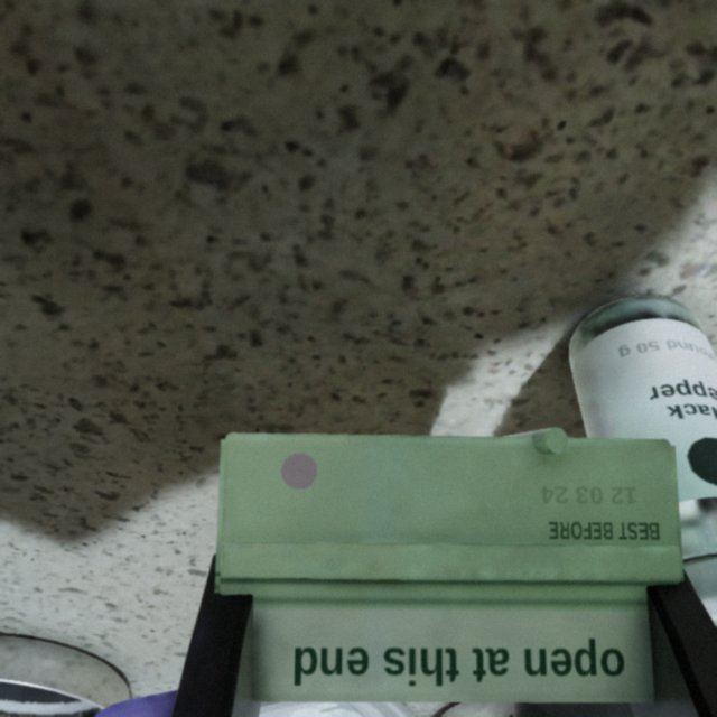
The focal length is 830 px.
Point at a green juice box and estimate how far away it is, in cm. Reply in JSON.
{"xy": [400, 521], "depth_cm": 11.8}
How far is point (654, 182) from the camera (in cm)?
22.3
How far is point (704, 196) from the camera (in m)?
0.227
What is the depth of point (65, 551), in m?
0.367
